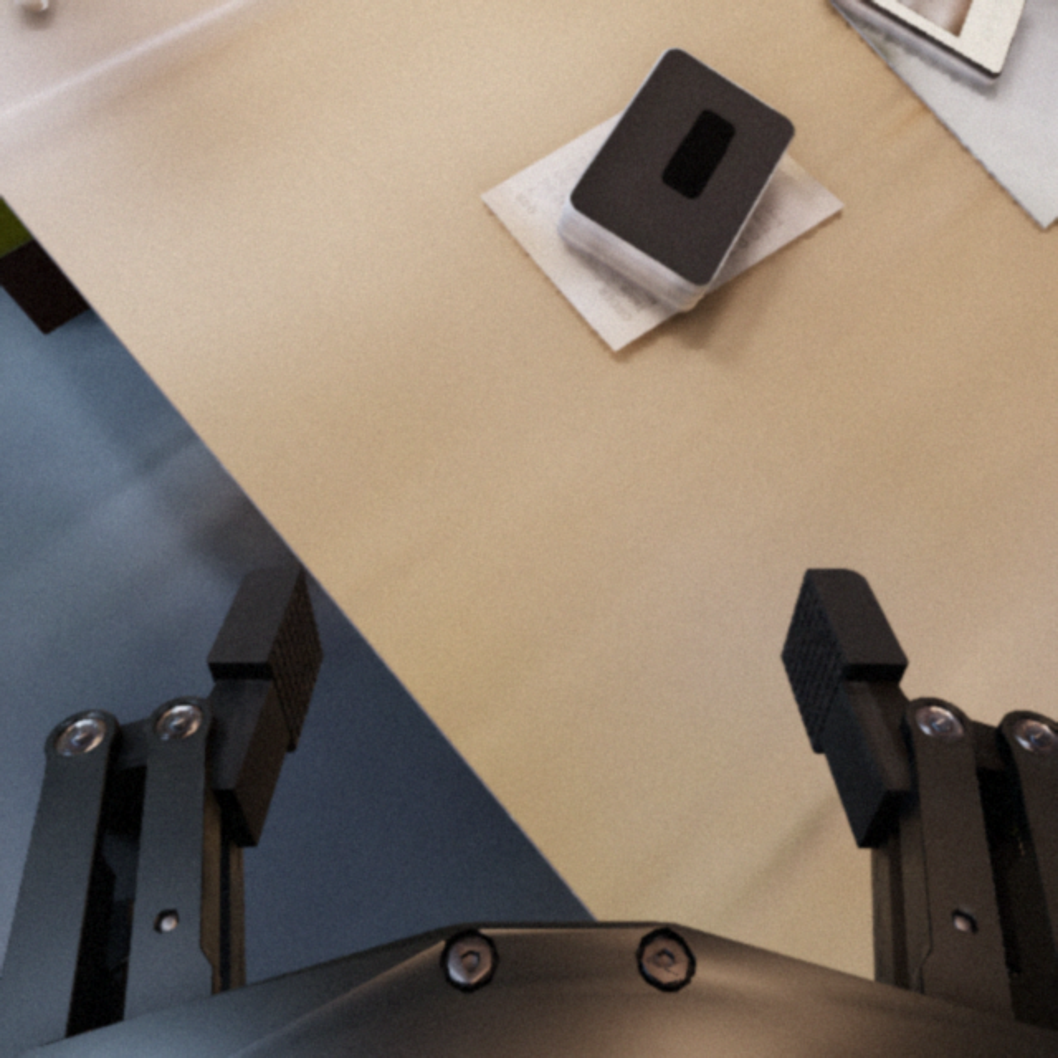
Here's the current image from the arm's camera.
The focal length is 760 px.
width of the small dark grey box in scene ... 5.9 cm.
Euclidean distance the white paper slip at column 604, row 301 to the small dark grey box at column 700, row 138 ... 7.1 cm.
